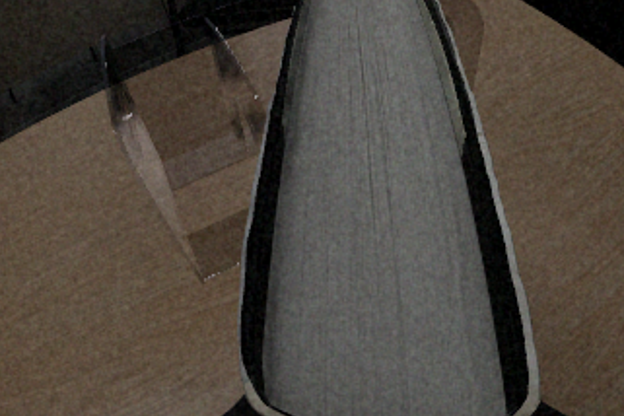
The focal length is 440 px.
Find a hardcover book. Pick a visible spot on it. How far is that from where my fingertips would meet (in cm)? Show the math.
Where the fingertips would meet: at (373, 360), depth ≈ 10.9 cm
Hardcover book: at (364, 187), depth ≈ 7.7 cm
Ahead = object depth − fingertip depth = 7.7 − 10.9 = -3.2 cm
Right of the fingertips ≈ -0.2 cm
Down from the fingertips ≈ -4.5 cm
Straight-line distance = √(ahead² + right² + down²) = √((-3.2)² + (-0.2)² + (-4.5)²) = 5.5 cm
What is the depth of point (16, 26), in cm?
107.9
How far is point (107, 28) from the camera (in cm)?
132.6
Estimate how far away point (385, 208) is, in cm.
7.4
